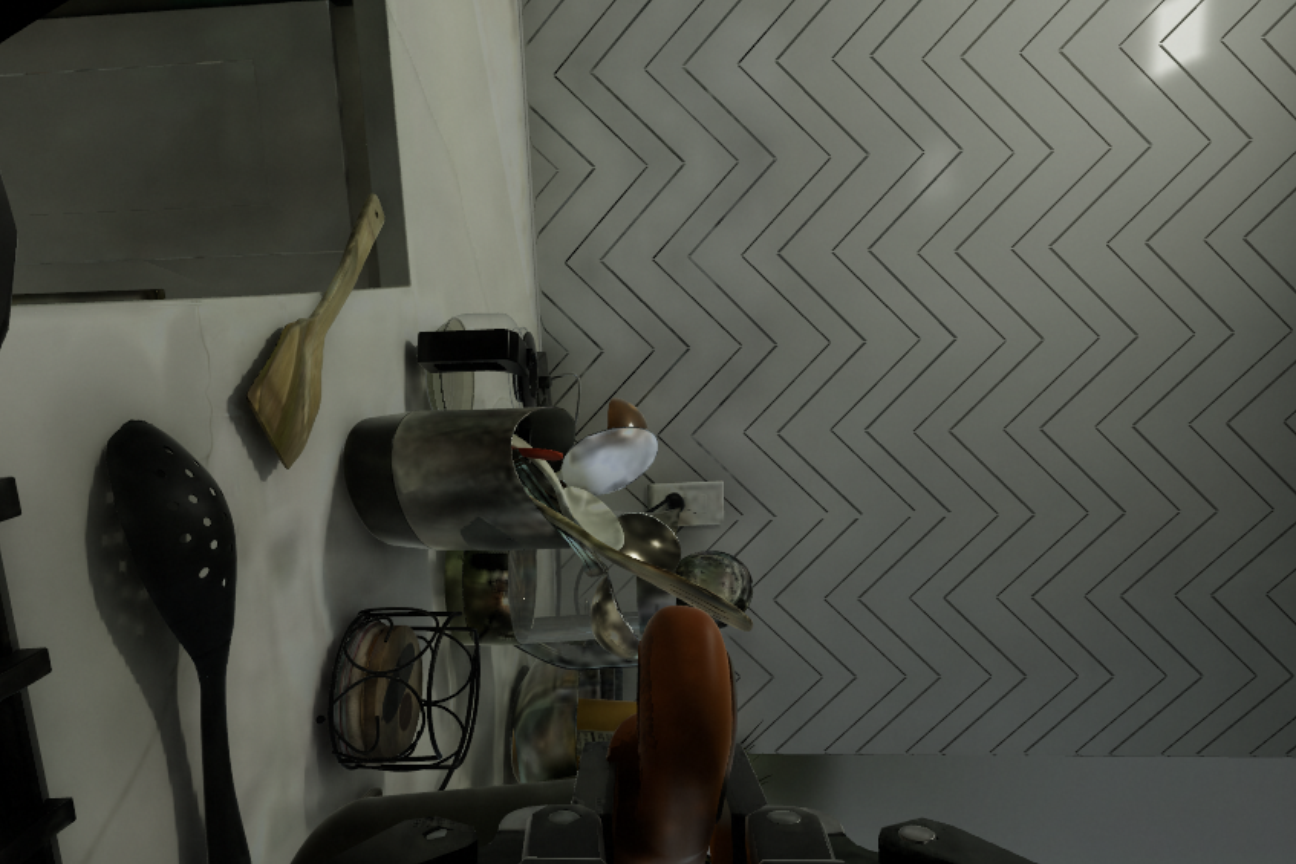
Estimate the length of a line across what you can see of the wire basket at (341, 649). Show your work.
Real size: about 11.8 cm
Opposite edges: (401, 772), (407, 607)
Size in the image = sqrt((407 - 401)^2 + (772 - 607)^2) = 165 px
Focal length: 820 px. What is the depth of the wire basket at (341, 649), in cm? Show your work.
Depth = focal length * real size / size in the image = 820 * 11.8 / 165 = 58.6 cm
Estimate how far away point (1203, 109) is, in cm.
127.5
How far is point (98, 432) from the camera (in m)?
0.37
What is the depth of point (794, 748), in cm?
151.9
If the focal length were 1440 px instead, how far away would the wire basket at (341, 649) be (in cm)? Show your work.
Depth = focal length * real size / size in the image = 1440 * 11.8 / 165 = 103.0 cm
